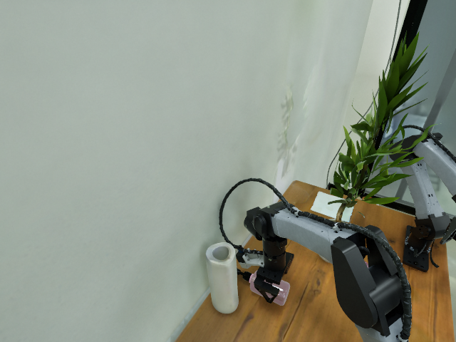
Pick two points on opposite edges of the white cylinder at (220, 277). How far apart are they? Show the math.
Real size ≈ 7.3 cm
Opposite edges: (208, 278), (237, 277)
Size in the image = √((237 − 208)² + (278 − 277)²) = 29 px
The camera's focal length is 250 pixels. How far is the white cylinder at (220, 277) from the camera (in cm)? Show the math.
Distance = focal length × real size ÷ size in the image = 250 × 7.3 ÷ 29 = 62.9 cm
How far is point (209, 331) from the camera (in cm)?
67.4
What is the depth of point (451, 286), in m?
1.559
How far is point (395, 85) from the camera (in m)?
0.541
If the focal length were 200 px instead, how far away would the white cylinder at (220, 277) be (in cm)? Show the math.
Distance = focal length × real size ÷ size in the image = 200 × 7.3 ÷ 29 = 50.3 cm
